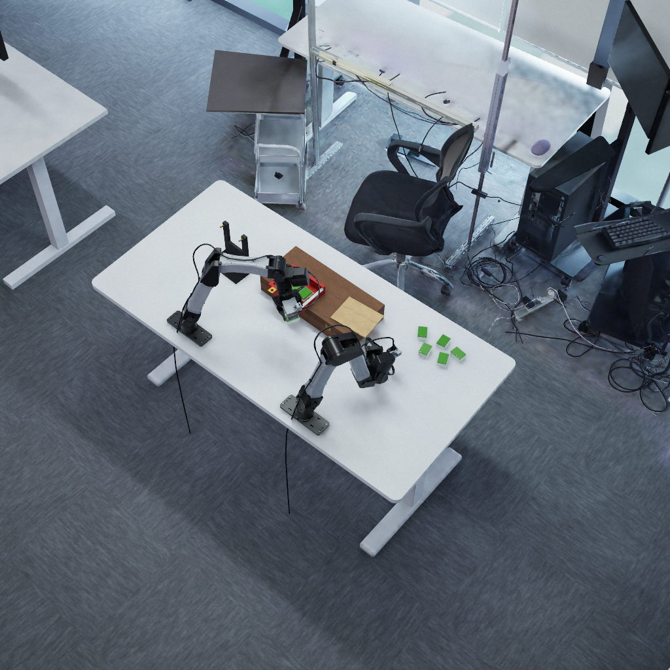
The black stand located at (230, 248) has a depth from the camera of 4.13 m.
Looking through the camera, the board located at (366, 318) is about 3.88 m away.
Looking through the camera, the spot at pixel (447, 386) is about 3.81 m away.
